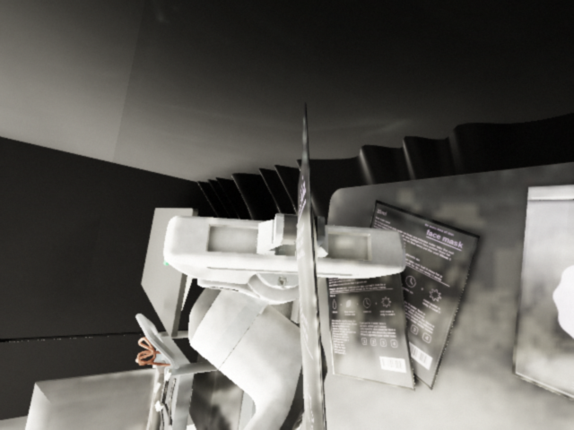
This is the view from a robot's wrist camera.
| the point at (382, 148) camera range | 119.8 cm |
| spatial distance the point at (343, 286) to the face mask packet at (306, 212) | 37.3 cm |
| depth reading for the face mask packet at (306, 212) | 7.6 cm |
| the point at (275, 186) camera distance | 189.9 cm |
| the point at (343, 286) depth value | 42.5 cm |
